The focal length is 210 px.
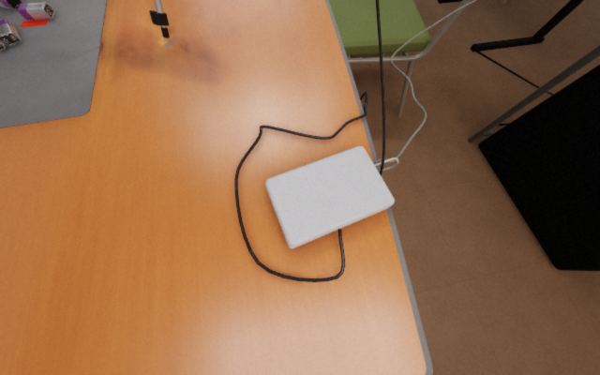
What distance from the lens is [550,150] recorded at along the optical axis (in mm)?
887

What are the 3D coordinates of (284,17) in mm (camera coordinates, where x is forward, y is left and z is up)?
(427, 32, 352)

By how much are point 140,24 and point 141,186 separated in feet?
1.151

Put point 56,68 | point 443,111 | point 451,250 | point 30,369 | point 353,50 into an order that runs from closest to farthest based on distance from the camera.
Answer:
point 30,369 → point 56,68 → point 353,50 → point 451,250 → point 443,111

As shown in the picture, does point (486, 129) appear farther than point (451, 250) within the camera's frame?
Yes

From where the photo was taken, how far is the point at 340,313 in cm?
24.3

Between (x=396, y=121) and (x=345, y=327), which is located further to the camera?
(x=396, y=121)

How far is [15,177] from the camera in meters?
0.291

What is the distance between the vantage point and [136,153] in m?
0.309

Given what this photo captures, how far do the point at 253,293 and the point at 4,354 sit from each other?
268mm

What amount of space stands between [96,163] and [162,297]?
8.70 inches

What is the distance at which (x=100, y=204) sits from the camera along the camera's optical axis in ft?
0.921

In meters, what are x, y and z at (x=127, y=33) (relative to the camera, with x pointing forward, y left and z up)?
(0.398, 0.333, 0.297)

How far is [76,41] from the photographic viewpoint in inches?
15.11

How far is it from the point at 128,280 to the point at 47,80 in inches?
15.07

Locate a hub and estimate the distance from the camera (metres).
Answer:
[321,197], 0.264 metres

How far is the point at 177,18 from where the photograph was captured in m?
0.417

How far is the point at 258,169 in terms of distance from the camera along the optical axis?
0.305 meters
